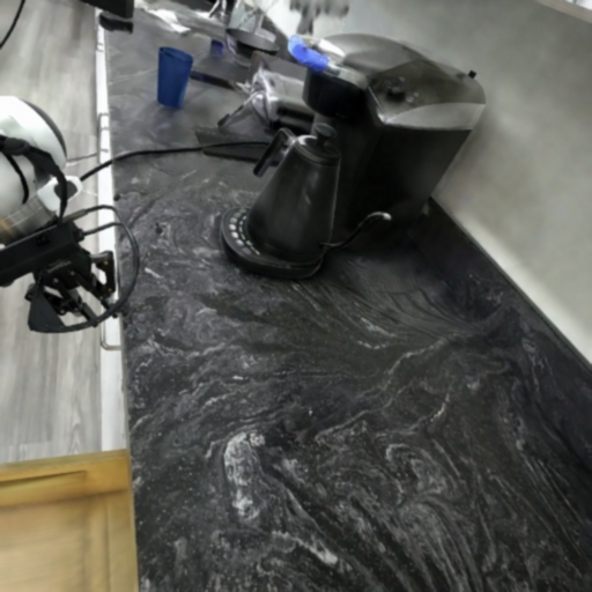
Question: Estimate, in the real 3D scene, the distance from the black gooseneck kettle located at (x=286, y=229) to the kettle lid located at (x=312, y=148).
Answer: 12.5 cm

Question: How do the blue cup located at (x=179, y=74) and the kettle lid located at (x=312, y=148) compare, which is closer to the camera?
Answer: the kettle lid

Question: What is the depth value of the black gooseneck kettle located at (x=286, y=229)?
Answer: 69.0 cm

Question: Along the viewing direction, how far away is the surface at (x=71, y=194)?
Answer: 60.8 cm

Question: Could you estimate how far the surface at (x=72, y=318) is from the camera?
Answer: 161.2 cm

